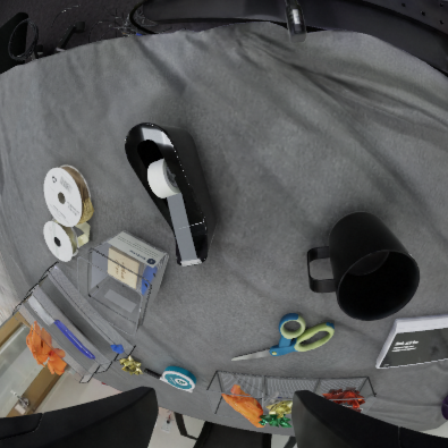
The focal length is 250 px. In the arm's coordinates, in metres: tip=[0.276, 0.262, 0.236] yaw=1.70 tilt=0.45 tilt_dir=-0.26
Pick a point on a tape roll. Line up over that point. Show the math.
Tape roll: pixel (166, 184)
Where the gripper would land: (275, 181)
Error right in the picture ≈ -0.104 m
Error up in the picture ≈ 0.010 m
Picture right, in the arm's axes = (cos(yaw), sin(yaw)) = (cos(1.70), sin(1.70)) = (-0.129, 0.992)
Picture up, in the arm's axes = (-sin(yaw), cos(yaw)) = (-0.992, -0.129)
Move = error right * picture right + error up * picture up = -0.104 * (-0.129, 0.992) + 0.010 * (-0.992, -0.129) = (0.003, -0.104) m
New position = tip + move = (0.276, 0.262) + (0.003, -0.104) = (0.279, 0.158) m
Length of the move = sqrt(0.003^2 + (-0.104)^2) = 0.104 m
Lined up before moving (within 0.02 m)? 0.104 >= 0.02, so no
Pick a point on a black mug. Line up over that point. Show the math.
Black mug: pixel (366, 271)
Where the gripper would land: (275, 181)
Error right in the picture ≈ 0.119 m
Error up in the picture ≈ -0.091 m
Picture right, in the arm's axes = (cos(yaw), sin(yaw)) = (cos(1.70), sin(1.70)) = (-0.129, 0.992)
Picture up, in the arm's axes = (-sin(yaw), cos(yaw)) = (-0.992, -0.129)
Move = error right * picture right + error up * picture up = 0.119 * (-0.129, 0.992) + (-0.091) * (-0.992, -0.129) = (0.075, 0.130) m
New position = tip + move = (0.276, 0.262) + (0.075, 0.130) = (0.351, 0.392) m
Length of the move = sqrt(0.075^2 + 0.130^2) = 0.150 m
Lined up before moving (within 0.02 m)? 0.150 >= 0.02, so no
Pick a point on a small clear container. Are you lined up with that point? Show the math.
Small clear container: pixel (143, 265)
Where the gripper would land: (275, 181)
Error right in the picture ≈ -0.155 m
Error up in the picture ≈ -0.099 m
Picture right, in the arm's axes = (cos(yaw), sin(yaw)) = (cos(1.70), sin(1.70)) = (-0.129, 0.992)
Picture up, in the arm's axes = (-sin(yaw), cos(yaw)) = (-0.992, -0.129)
Move = error right * picture right + error up * picture up = -0.155 * (-0.129, 0.992) + (-0.099) * (-0.992, -0.129) = (0.118, -0.141) m
New position = tip + move = (0.276, 0.262) + (0.118, -0.141) = (0.394, 0.121) m
Length of the move = sqrt(0.118^2 + (-0.141)^2) = 0.184 m
Lined up (within 0.02 m)? 0.184 >= 0.02, so no
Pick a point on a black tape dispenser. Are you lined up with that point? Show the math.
Black tape dispenser: pixel (180, 149)
Where the gripper would land: (275, 181)
Error right in the picture ≈ -0.093 m
Error up in the picture ≈ 0.042 m
Picture right, in the arm's axes = (cos(yaw), sin(yaw)) = (cos(1.70), sin(1.70)) = (-0.129, 0.992)
Picture up, in the arm's axes = (-sin(yaw), cos(yaw)) = (-0.992, -0.129)
Move = error right * picture right + error up * picture up = -0.093 * (-0.129, 0.992) + 0.042 * (-0.992, -0.129) = (-0.030, -0.098) m
New position = tip + move = (0.276, 0.262) + (-0.030, -0.098) = (0.246, 0.164) m
Length of the move = sqrt((-0.030)^2 + (-0.098)^2) = 0.102 m
Lined up (within 0.02 m)? 0.102 >= 0.02, so no
